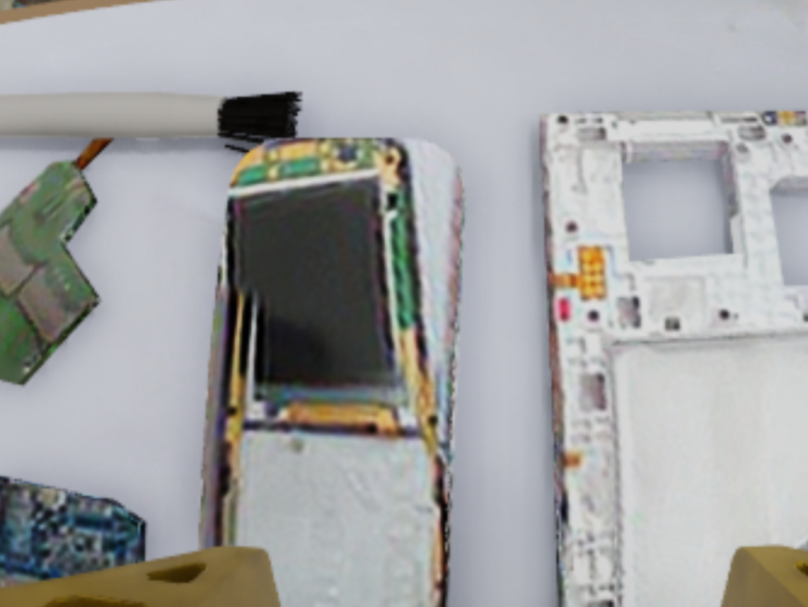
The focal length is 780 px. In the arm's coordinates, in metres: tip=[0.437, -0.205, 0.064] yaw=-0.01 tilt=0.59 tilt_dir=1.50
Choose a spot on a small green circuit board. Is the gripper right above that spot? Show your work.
Small green circuit board: at (3, 310)
Spot straight below the gripper: (486, 536)
Offset right in the image ≈ -0.111 m
Offset up in the image ≈ 0.044 m
Image right, in the arm's axes = (cos(yaw), sin(yaw)) = (cos(-0.01), sin(-0.01)) = (1.000, -0.010)
Image up, in the arm's axes = (-sin(yaw), cos(yaw)) = (0.010, 1.000)
Move = offset right × image right + offset up × image up = -0.111 × (1.000, -0.010) + 0.044 × (0.010, 1.000) = (-0.111, 0.045) m
Target = tip + move = (0.437, -0.205) + (-0.111, 0.045) = (0.326, -0.160) m
Length of the move = √((-0.111)² + 0.045²) = 0.120 m
Lined up (within 0.02 m)? 0.120 ≥ 0.02, so no
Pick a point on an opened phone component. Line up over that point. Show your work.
Opened phone component: at (368, 584)
Spot straight below the gripper: (486, 536)
Offset right in the image ≈ -0.022 m
Offset up in the image ≈ -0.008 m
Image right, in the arm's axes = (cos(yaw), sin(yaw)) = (cos(-0.01), sin(-0.01)) = (1.000, -0.010)
Image up, in the arm's axes = (-sin(yaw), cos(yaw)) = (0.010, 1.000)
Move = offset right × image right + offset up × image up = -0.022 × (1.000, -0.010) + (-0.008) × (0.010, 1.000) = (-0.022, -0.008) m
Target = tip + move = (0.437, -0.205) + (-0.022, -0.008) = (0.415, -0.213) m
Length of the move = √((-0.022)² + (-0.008)²) = 0.023 m
Already lined up (within 0.02 m)? 0.023 ≥ 0.02, so no
